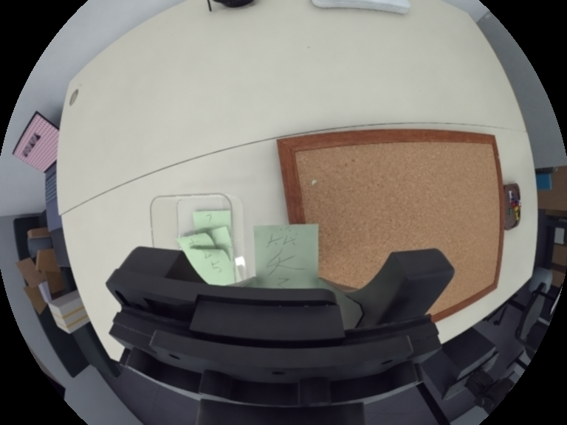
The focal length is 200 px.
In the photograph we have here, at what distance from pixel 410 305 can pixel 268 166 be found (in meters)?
0.213

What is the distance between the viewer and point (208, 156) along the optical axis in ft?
0.779

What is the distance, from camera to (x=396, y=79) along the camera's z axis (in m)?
0.216

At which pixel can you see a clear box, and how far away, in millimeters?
(164, 219), 212 millimeters

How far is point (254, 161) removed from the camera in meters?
0.235

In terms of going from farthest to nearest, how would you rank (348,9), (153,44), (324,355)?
1. (153,44)
2. (348,9)
3. (324,355)

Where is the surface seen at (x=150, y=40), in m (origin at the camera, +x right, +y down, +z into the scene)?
(-0.267, -0.344, 0.227)

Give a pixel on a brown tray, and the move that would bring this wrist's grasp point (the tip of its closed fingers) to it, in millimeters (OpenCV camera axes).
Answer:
[508, 223], offset (434, -35, 51)

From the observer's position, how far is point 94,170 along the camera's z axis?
9.81 inches

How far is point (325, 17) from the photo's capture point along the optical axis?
0.695ft

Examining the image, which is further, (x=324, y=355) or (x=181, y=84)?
(x=181, y=84)

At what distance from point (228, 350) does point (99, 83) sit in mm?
552

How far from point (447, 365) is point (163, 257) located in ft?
2.059

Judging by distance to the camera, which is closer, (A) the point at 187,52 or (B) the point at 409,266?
(B) the point at 409,266

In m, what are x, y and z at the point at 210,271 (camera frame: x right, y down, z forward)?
(-0.094, 0.077, 0.239)

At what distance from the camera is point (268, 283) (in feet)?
0.514

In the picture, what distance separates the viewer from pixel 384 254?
22.1 centimetres

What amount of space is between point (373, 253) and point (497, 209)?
0.276 metres

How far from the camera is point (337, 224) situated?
22.2cm
